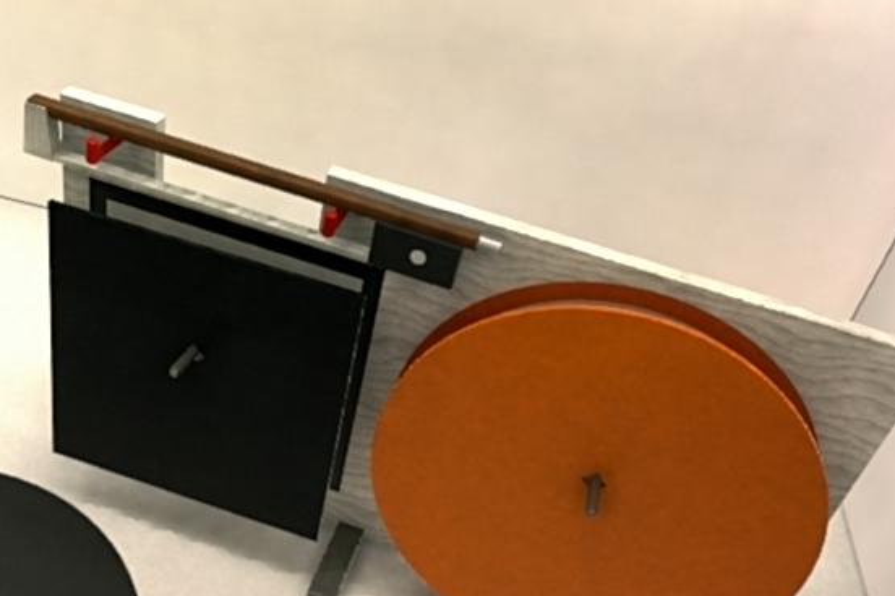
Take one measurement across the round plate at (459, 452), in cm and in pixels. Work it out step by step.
True span ≈ 18.8 cm
Edge pixels: (375, 427), (825, 539)
Span in the image = √((825 - 375)² + (539 - 427)²) = 464 px
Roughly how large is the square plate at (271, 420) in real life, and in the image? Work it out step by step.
True span ≈ 14.0 cm
Edge pixels: (50, 330), (341, 418)
Span in the image = √((341 - 50)² + (418 - 330)²) = 304 px
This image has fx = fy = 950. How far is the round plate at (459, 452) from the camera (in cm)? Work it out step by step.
Distance = focal length · true span / span in the image = 950 · 18.8 / 464 = 38.5 cm
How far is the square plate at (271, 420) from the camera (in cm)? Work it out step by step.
Distance = focal length · true span / span in the image = 950 · 14.0 / 304 = 43.8 cm
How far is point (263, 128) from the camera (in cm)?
63.1
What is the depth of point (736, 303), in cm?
36.7
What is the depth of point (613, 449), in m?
0.385
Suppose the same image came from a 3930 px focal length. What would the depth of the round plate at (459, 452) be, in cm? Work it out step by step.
Distance = focal length · true span / span in the image = 3930 · 18.8 / 464 = 159.2 cm
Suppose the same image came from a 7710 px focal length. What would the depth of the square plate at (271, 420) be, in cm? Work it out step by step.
Distance = focal length · true span / span in the image = 7710 · 14.0 / 304 = 355.1 cm
